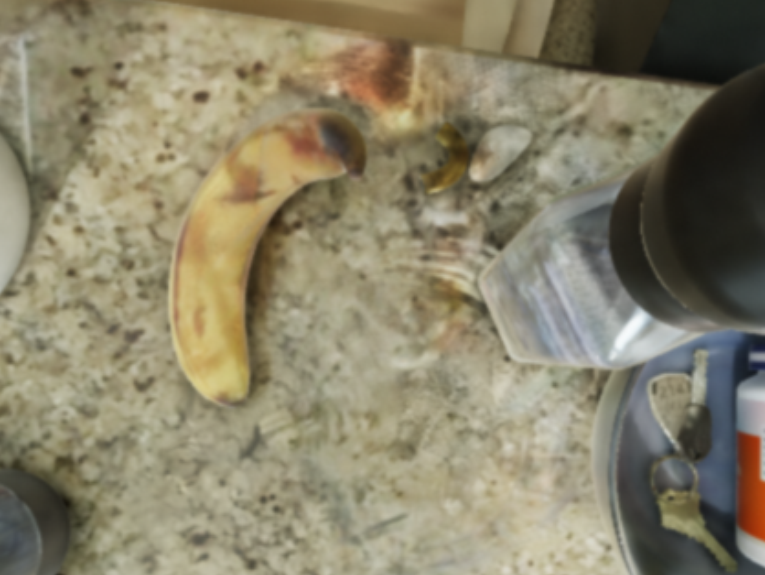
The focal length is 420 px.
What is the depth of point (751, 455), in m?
0.204
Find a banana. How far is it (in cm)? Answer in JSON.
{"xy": [324, 138], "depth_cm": 19.7}
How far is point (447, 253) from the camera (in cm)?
23.9
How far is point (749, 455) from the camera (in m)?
0.205
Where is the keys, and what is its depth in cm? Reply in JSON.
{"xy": [692, 434], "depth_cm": 22.3}
